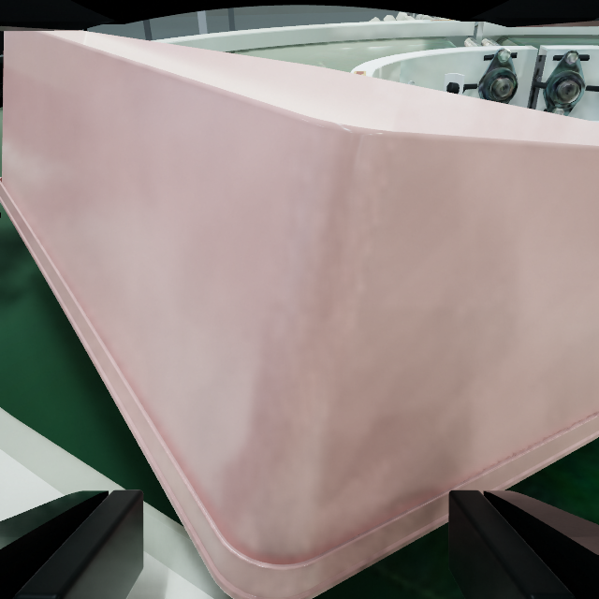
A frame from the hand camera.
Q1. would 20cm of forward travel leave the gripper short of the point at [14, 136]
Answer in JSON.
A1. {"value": false}

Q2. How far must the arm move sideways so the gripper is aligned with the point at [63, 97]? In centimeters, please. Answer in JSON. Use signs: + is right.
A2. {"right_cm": -8.6}

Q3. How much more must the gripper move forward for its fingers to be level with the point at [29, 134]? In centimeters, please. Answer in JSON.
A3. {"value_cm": 11.4}

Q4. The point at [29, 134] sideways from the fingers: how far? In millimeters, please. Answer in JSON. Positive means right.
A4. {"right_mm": -123}

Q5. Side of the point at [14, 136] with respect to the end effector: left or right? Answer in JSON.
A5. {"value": "left"}

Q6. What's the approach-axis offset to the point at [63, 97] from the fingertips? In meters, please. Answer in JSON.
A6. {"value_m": 0.064}

